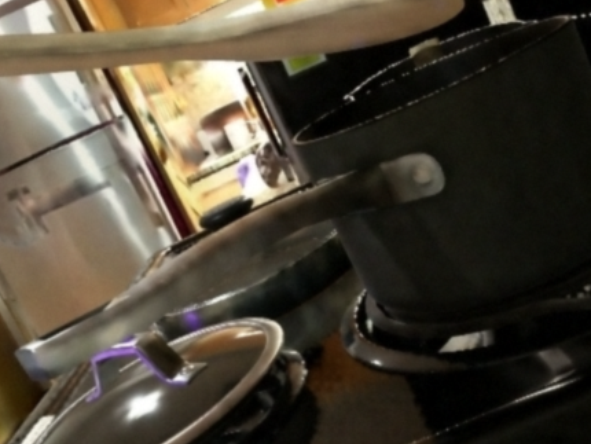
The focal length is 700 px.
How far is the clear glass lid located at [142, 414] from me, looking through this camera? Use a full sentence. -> The clear glass lid located at [142, 414] has a depth from the camera of 38.9 cm.
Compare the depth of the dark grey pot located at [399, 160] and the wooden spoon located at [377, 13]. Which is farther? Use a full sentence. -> Between the dark grey pot located at [399, 160] and the wooden spoon located at [377, 13], the one lying at greater depth is the dark grey pot.
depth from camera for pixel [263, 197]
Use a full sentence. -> The depth of pixel [263, 197] is 148.2 cm.
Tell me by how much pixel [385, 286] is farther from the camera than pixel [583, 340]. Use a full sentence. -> In this image, pixel [385, 286] is behind pixel [583, 340] by roughly 7.2 cm.
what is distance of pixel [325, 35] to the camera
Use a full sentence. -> The picture puts pixel [325, 35] at a depth of 25.1 cm.
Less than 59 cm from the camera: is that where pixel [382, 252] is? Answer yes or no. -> yes
